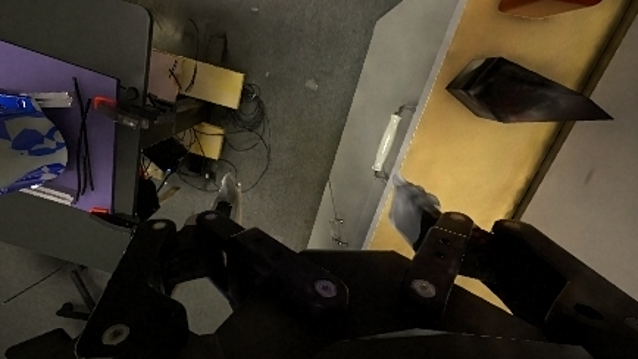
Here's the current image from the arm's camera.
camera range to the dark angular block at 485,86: 37.1 cm
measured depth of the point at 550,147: 47.4 cm
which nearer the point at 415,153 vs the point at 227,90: the point at 415,153
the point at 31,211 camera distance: 57.8 cm
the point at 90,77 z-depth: 48.8 cm
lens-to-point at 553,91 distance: 33.7 cm
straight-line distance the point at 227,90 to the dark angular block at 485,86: 99.9 cm
